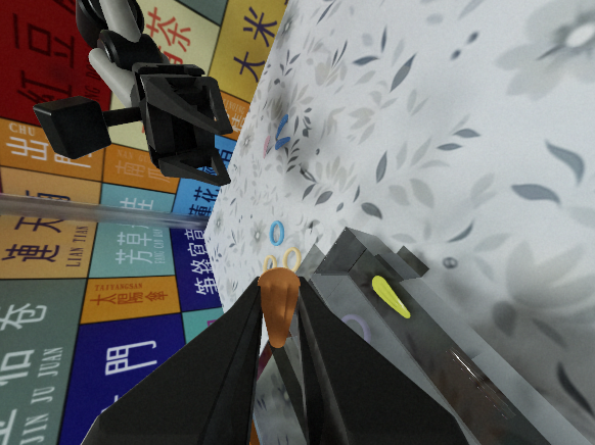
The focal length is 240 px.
**Give me the range from the camera to the yellow-green hair clip near [382, 291].
[A] 24 centimeters
[B] 14 centimeters
[C] 9 centimeters**
A

**Find how much deeper point [467, 31] is than point [261, 282] in this image.
[A] 12 centimeters
[B] 21 centimeters
[C] 7 centimeters**
A

**From the camera, how far is the orange hair clip near [280, 311]?
[A] 11 centimeters
[B] 16 centimeters
[C] 7 centimeters**
A

**Along the viewing direction, how far away is point [314, 15]?
[A] 39 centimeters
[B] 23 centimeters**
A

**Roughly how far is the grey transparent storage box near [500, 411] from the orange hair clip near [280, 311] in the actual scene?
[A] 9 centimeters
[B] 18 centimeters
[C] 34 centimeters
[D] 66 centimeters**
B

**Does the grey transparent storage box near [500, 411] appear deeper in the image than point [390, 154]?
[A] Yes
[B] No**
B

**From where this photo was taken, how far away is point [456, 203]?
[A] 5 centimeters
[B] 20 centimeters
[C] 10 centimeters
[D] 3 centimeters**
B

